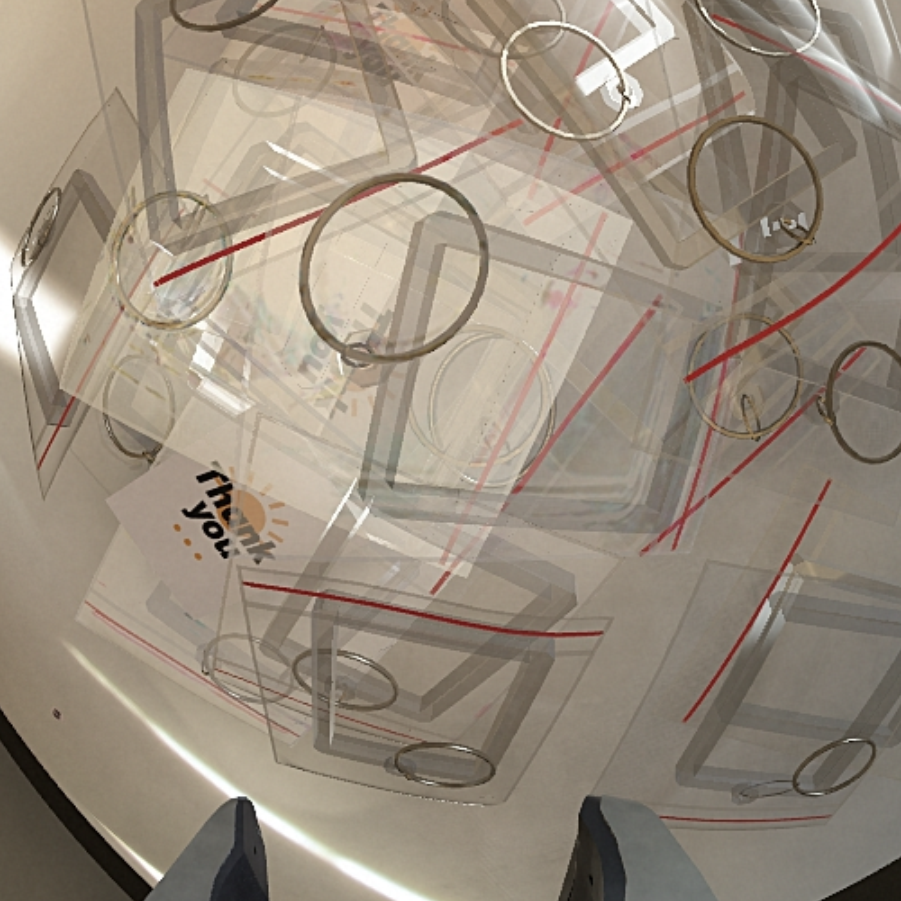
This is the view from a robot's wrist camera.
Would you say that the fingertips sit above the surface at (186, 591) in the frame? No.
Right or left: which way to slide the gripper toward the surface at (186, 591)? Left.
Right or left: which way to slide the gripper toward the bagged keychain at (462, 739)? Right.
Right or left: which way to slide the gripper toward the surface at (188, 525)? Left.
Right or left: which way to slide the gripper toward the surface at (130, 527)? Left.
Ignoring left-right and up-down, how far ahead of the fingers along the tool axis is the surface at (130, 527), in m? 0.03 m.
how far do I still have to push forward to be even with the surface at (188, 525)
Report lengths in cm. 3 cm.
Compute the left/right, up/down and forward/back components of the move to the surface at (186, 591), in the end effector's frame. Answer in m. Left 0.05 m / up 0.03 m / forward 0.03 m.
